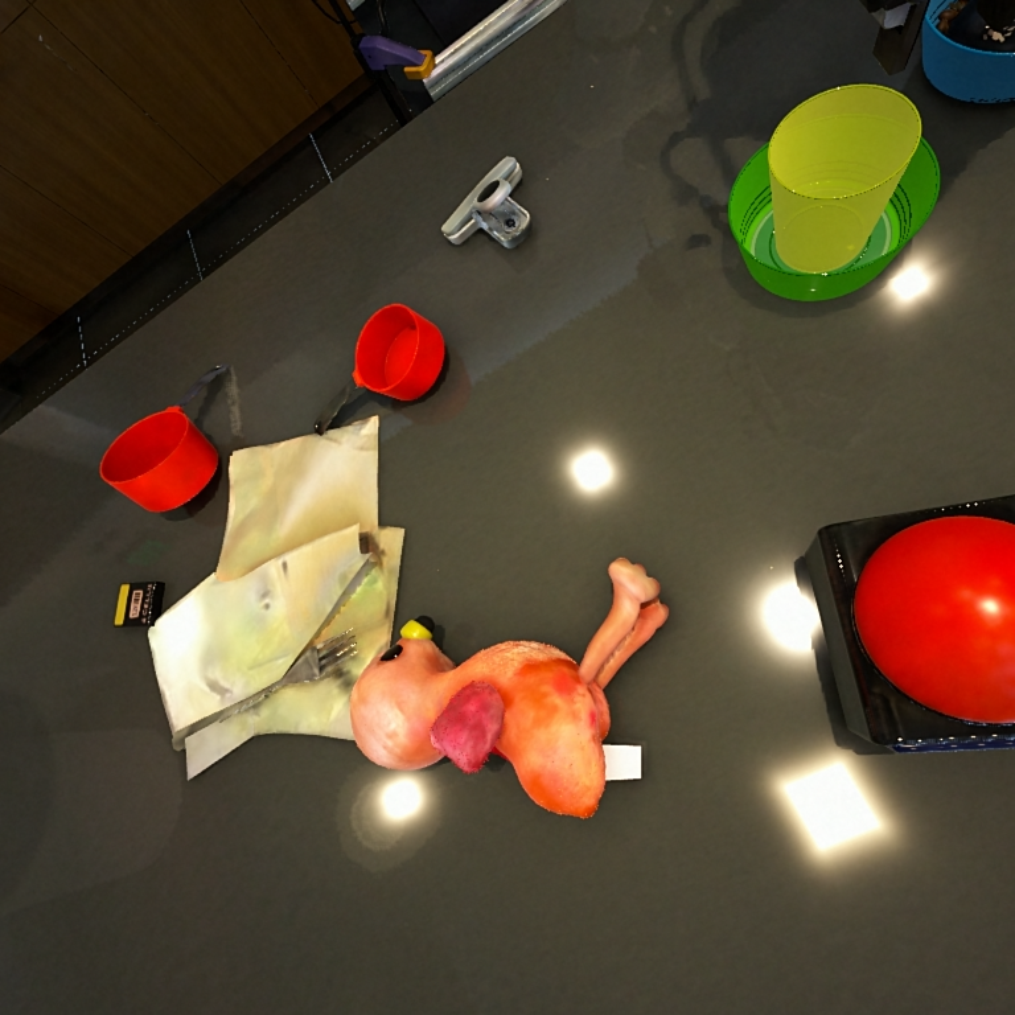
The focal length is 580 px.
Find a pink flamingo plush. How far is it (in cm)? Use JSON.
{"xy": [409, 681], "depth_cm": 36.6}
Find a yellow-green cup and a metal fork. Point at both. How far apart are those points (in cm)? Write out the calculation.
Yellow-green cup: at (818, 155), depth ~ 37.9 cm
Metal fork: at (312, 669), depth ~ 45.2 cm
Gap in the image plane ~ 50.3 cm
Depth gap = 45.2 - 37.9 = 7.3 cm
Total distance = sqrt(gap in the image plane**2 + depth gap**2) = sqrt(50.3**2 + 7.3**2) = 50.8 cm
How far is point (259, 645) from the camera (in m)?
0.479
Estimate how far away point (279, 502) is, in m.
0.515
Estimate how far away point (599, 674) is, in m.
0.373
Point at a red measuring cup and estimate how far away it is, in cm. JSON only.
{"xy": [397, 345], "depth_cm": 51.5}
